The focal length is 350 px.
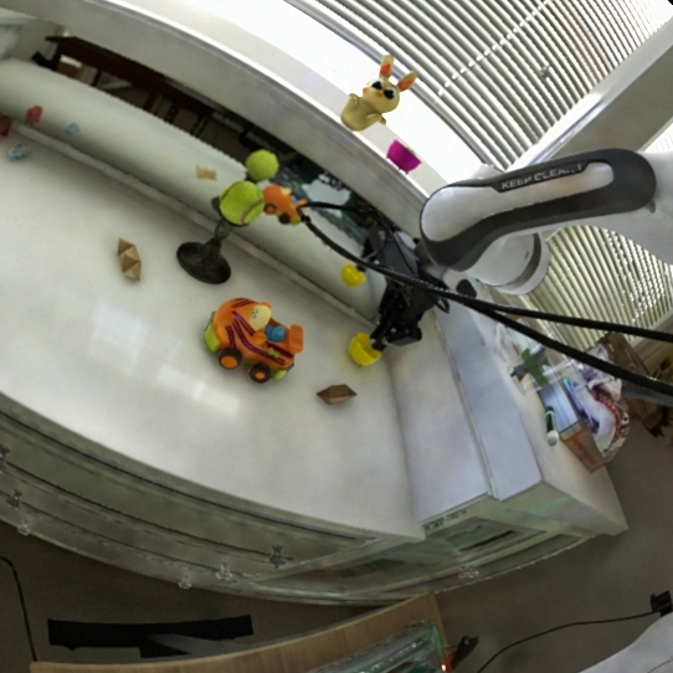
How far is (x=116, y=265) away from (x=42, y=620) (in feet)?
3.233

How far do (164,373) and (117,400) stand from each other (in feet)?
0.222

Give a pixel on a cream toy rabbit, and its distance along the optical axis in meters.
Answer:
(385,98), 0.418 meters

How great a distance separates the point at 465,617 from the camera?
1.116 meters

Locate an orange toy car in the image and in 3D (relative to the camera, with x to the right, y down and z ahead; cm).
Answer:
(250,337), at (-10.0, 0.0, 40.1)

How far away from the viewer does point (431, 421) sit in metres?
0.546

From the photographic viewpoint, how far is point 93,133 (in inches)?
17.21

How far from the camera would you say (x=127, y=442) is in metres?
0.271

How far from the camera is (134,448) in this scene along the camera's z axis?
0.893 feet

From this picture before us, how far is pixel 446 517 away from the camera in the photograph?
0.445 metres

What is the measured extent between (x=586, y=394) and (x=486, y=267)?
450mm

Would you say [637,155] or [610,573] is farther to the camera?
[610,573]

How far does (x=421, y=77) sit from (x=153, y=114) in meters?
0.430

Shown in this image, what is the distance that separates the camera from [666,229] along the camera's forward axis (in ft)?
0.619

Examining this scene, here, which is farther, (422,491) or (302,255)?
(302,255)

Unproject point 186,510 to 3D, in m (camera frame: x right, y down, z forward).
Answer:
(-0.186, 0.217, 0.373)

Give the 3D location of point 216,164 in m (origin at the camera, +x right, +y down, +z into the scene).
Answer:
(-0.194, -0.291, 0.517)

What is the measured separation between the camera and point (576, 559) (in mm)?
928

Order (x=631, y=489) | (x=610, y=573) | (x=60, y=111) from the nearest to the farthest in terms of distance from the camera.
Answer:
(x=60, y=111) → (x=610, y=573) → (x=631, y=489)
